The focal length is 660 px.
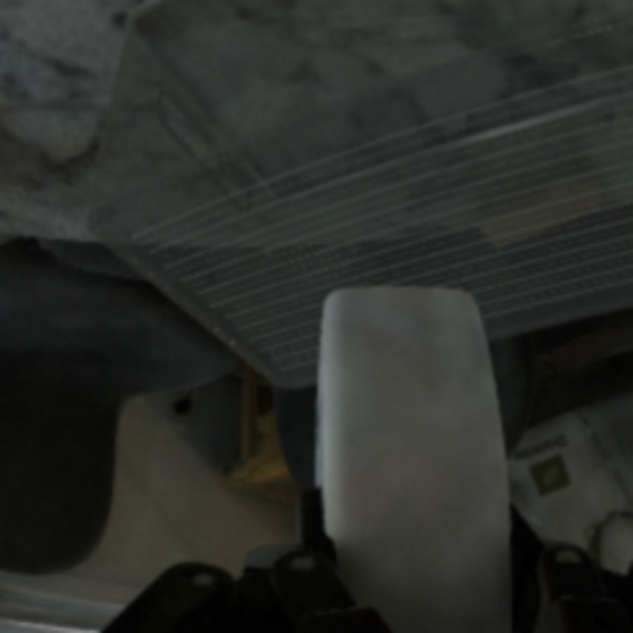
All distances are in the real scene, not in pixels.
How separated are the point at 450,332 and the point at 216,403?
65.78 inches

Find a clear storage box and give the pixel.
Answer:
(282,116)

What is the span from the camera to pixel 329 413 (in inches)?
5.72

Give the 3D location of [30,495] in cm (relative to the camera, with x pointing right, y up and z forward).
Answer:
(-53.8, -32.6, 111.9)

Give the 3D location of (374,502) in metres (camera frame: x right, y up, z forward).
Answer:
(0.012, -0.038, 0.132)

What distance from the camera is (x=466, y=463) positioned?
0.137m

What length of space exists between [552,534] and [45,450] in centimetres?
104.4

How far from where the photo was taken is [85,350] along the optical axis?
1091mm

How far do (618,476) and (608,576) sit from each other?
1.222 metres

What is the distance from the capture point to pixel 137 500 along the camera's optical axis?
145.9 cm

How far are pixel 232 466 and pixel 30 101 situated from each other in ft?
4.982

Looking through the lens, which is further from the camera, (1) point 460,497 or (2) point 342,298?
(2) point 342,298

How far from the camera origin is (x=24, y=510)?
110.4 centimetres

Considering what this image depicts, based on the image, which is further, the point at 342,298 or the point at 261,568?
the point at 342,298

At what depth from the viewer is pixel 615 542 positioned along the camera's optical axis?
3.816 feet

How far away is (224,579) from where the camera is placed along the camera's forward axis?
108 mm

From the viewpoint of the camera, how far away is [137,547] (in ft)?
4.598
